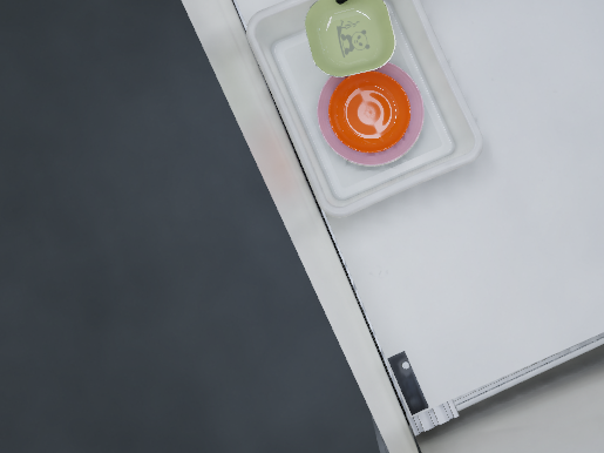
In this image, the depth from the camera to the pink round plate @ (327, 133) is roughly 1.78m.
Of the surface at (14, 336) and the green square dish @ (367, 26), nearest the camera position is the green square dish @ (367, 26).
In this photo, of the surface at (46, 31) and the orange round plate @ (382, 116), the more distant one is the surface at (46, 31).
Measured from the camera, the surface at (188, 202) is 2.57m away.
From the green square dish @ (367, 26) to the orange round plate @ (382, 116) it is 0.21m.
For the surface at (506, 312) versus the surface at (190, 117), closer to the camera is the surface at (506, 312).
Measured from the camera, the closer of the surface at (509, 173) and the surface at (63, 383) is the surface at (509, 173).
